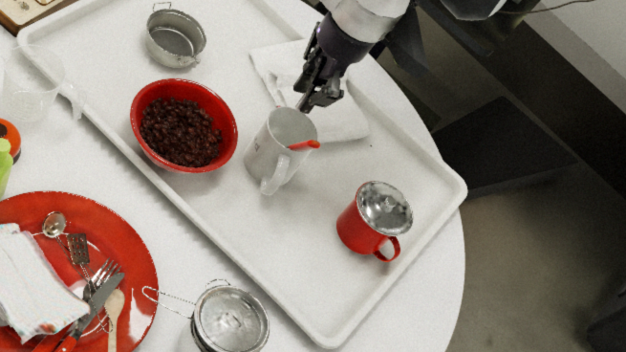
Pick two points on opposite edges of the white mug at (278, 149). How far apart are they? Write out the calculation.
Actual size ~ 8.1 cm
Edges: (256, 133), (300, 165)
Size in pixels = sqrt((300 - 256)**2 + (165 - 133)**2) = 54 px
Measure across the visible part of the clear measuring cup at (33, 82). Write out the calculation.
Actual size ~ 10.3 cm
Edges: (2, 81), (81, 86)
Size in pixels = sqrt((81 - 2)**2 + (86 - 81)**2) = 79 px
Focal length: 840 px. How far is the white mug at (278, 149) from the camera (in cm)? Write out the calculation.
Distance = focal length * actual size / size in pixels = 840 * 8.1 / 54 = 126.0 cm
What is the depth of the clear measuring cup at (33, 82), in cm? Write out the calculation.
Distance = focal length * actual size / size in pixels = 840 * 10.3 / 79 = 109.5 cm
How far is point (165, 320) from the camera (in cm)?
110.5
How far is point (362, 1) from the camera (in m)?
1.026
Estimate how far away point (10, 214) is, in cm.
108.0
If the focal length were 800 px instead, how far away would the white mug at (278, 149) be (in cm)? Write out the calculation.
Distance = focal length * actual size / size in pixels = 800 * 8.1 / 54 = 120.0 cm
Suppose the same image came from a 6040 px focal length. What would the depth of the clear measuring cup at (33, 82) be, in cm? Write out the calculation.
Distance = focal length * actual size / size in pixels = 6040 * 10.3 / 79 = 787.5 cm
